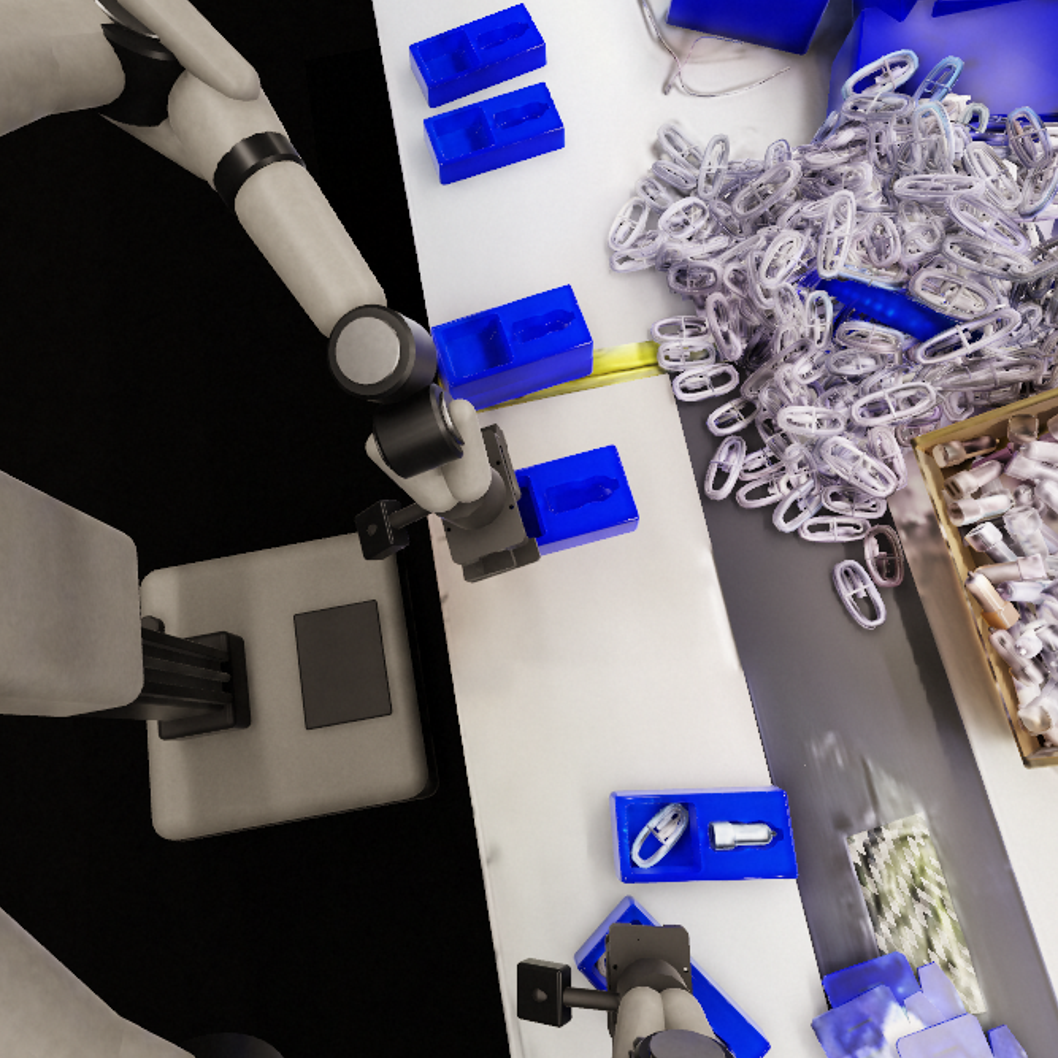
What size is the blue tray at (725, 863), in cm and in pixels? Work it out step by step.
Real size ≈ 16.6 cm
Edge pixels: (612, 837), (791, 832)
Size in pixels = √((791 - 612)² + (837 - 832)²) = 179 px
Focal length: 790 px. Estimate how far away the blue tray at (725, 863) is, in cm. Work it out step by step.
Depth = focal length × real size / size in pixels = 790 × 16.6 / 179 = 73.3 cm
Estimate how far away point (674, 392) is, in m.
0.888
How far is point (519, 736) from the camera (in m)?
0.808
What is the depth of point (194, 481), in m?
1.693
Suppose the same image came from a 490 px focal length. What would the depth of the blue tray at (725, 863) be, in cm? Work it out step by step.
Depth = focal length × real size / size in pixels = 490 × 16.6 / 179 = 45.4 cm
